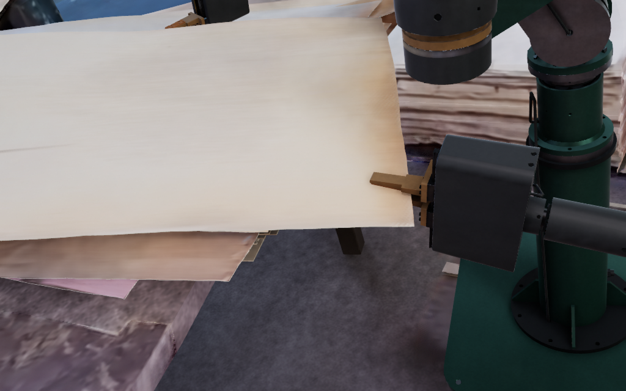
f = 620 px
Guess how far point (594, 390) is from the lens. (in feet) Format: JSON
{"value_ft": 3.8}

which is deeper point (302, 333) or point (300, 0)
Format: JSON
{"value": "point (302, 333)"}

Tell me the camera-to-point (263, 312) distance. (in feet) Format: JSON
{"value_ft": 6.1}

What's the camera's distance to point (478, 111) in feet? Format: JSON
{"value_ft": 6.6}

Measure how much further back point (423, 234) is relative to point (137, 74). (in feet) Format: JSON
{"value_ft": 3.6}

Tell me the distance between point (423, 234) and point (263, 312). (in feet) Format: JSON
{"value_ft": 1.8}

